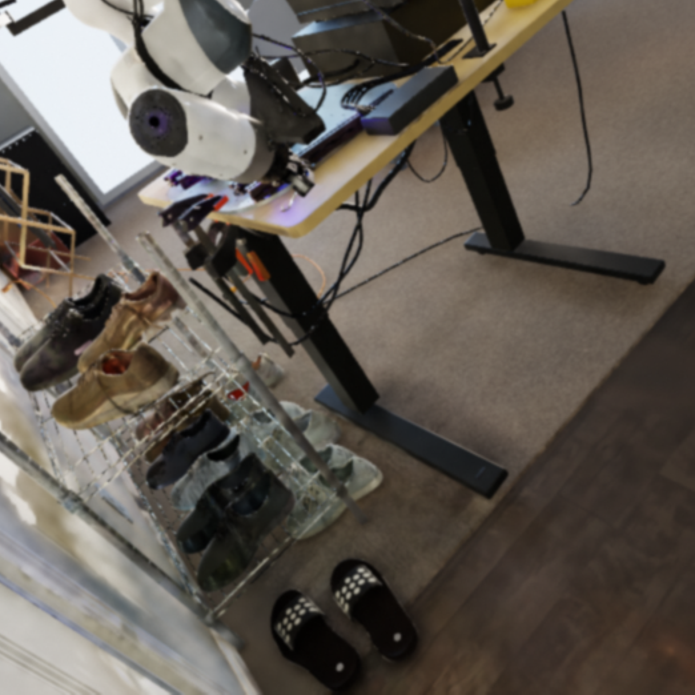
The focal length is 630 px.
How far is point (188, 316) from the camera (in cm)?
279.7
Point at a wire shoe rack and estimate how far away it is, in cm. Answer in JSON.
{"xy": [241, 362], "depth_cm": 121.7}
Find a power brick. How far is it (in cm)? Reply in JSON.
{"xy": [421, 97], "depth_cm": 108.8}
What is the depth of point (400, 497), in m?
1.556
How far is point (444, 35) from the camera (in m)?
1.344
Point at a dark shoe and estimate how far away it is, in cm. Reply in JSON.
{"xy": [220, 554], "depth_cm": 136.5}
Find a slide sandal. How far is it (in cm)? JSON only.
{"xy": [349, 579], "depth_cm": 137.7}
